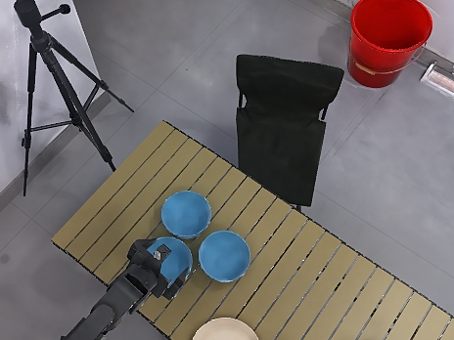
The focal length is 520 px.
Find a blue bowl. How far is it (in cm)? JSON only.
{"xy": [231, 259], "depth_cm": 144.3}
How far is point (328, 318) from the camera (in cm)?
136.8
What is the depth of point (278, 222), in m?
1.488
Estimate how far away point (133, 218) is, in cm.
151.2
